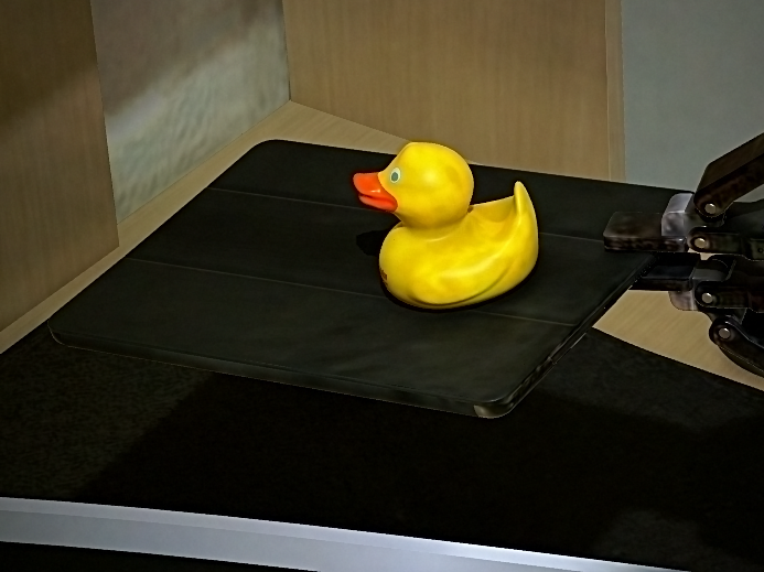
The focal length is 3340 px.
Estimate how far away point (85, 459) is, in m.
1.847
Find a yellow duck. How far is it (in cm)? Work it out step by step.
Location: (430, 203)
Edges: (428, 143), (475, 303)
Size in pixels = √((475 - 428)² + (303 - 143)²) = 167 px
Actual size ≈ 7.1 cm
Distance from the camera = focal length · actual size / size in pixels = 3340 · 7.1 / 167 = 142.0 cm
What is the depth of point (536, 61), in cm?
202.6
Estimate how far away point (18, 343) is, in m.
1.940
